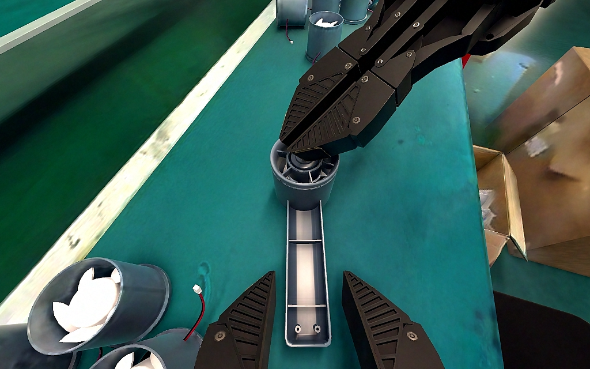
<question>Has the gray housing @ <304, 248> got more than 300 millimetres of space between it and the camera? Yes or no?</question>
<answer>no</answer>
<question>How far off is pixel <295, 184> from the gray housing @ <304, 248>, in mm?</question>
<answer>Close to 64 millimetres.</answer>
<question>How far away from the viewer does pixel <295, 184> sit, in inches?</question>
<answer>6.5 inches, roughly.</answer>
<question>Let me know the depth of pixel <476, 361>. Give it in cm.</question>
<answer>About 15.8 centimetres.</answer>
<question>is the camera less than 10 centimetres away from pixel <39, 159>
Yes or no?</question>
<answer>no</answer>
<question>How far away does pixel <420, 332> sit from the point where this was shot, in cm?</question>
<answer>Close to 10.1 centimetres.</answer>
